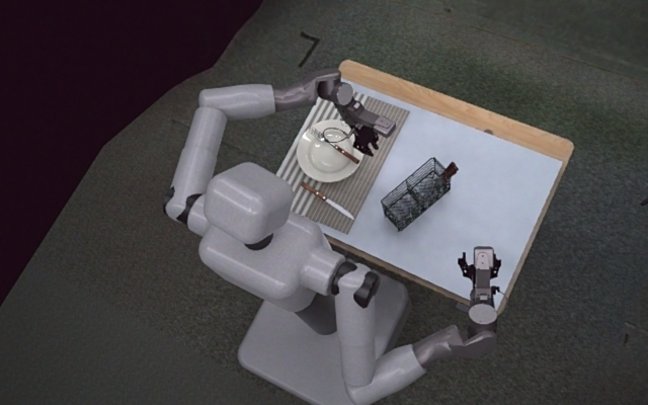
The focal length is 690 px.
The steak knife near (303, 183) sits two hundred nineteen centimetres from the camera.
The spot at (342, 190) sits two hundred seventeen centimetres from the camera.
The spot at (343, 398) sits two hundred thirty-six centimetres from the camera.
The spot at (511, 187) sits two hundred nine centimetres from the camera.
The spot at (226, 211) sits one hundred thirty-seven centimetres from the camera.
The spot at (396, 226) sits two hundred seven centimetres from the camera.
